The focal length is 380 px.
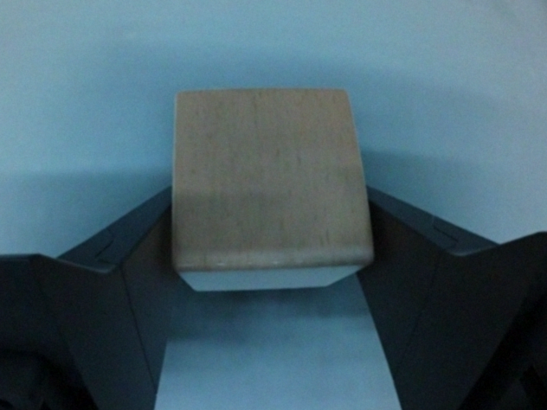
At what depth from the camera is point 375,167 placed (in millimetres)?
156

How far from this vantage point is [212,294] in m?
0.13

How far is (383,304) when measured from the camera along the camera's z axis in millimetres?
85

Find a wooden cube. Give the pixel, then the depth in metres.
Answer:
(267, 216), 0.083 metres

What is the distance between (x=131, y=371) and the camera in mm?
60

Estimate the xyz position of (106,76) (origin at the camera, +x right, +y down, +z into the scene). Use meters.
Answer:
(-0.068, -0.056, 0.144)

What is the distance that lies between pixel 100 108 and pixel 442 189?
0.15 meters

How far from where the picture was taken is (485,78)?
18.6cm

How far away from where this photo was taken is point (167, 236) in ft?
0.28

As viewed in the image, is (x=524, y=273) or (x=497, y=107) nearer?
(x=524, y=273)

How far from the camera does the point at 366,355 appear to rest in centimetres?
13.7

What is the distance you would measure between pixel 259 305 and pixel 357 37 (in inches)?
5.23

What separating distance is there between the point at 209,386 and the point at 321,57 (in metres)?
0.14

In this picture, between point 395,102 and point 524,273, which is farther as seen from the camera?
point 395,102

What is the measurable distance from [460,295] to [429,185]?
0.11 metres

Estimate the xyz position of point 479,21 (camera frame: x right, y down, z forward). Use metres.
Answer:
(0.133, -0.116, 0.199)

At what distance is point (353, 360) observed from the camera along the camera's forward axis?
13.5cm

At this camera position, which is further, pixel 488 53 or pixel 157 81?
pixel 488 53
